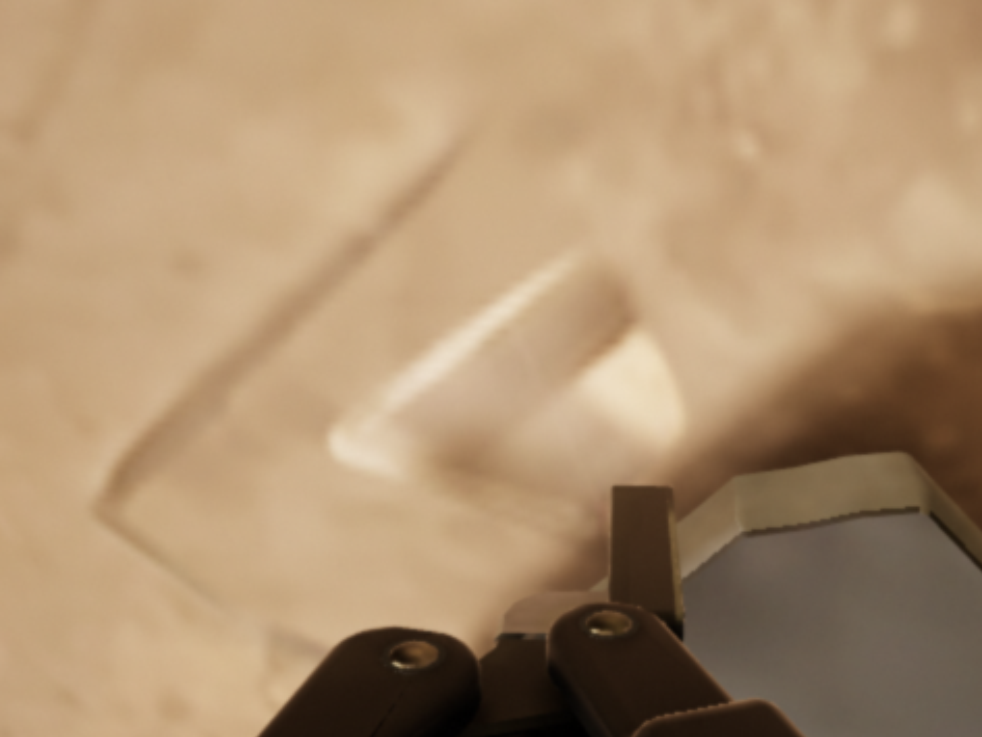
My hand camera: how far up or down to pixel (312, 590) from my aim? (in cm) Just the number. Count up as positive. -5
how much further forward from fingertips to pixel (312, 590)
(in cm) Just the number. 8
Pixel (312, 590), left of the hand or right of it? left
